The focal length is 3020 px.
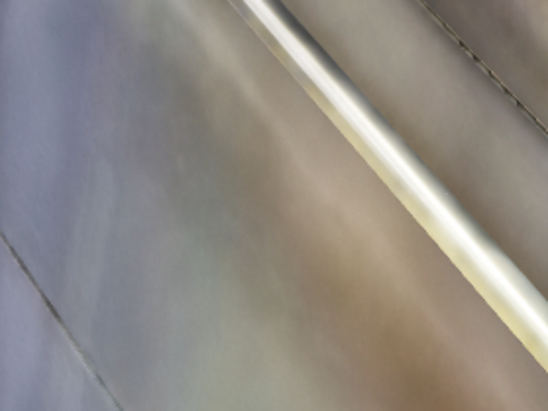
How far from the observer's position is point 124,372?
1218 mm

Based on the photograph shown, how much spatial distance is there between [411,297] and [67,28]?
11.28 inches

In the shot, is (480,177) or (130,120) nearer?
(480,177)

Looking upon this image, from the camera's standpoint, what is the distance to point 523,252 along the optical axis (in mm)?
887

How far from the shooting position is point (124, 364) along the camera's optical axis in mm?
1216

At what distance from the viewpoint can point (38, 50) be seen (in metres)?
1.24

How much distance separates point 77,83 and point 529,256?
0.36 metres

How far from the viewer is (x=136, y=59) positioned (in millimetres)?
1139

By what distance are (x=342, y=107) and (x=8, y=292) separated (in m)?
0.46

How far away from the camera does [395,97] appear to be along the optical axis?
0.94 m

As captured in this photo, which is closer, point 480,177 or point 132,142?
point 480,177

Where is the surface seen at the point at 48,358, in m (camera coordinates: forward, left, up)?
(1.299, 0.097, -0.066)

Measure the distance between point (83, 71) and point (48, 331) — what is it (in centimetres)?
14.7

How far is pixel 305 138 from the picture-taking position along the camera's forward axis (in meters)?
1.01

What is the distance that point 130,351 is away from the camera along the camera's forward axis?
120.6 cm

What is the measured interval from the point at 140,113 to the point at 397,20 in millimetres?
232

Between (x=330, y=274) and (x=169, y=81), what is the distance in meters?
0.13

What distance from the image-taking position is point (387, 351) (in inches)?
38.81

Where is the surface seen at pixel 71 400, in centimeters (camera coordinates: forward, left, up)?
(128.1, 8.6, -8.2)

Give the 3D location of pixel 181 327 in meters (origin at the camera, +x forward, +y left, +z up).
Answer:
(1.150, 0.035, -0.046)
